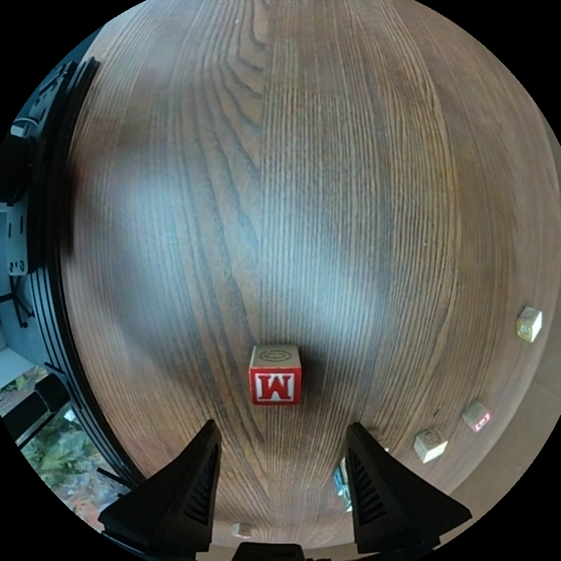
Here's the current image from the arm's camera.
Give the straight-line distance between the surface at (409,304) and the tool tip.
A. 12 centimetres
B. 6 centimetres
A.
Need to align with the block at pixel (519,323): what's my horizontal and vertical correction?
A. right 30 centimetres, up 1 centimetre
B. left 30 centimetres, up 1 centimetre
A.
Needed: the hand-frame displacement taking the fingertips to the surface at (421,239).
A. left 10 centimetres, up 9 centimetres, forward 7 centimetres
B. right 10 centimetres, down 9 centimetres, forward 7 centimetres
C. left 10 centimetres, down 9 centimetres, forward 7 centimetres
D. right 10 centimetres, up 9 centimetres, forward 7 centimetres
D.
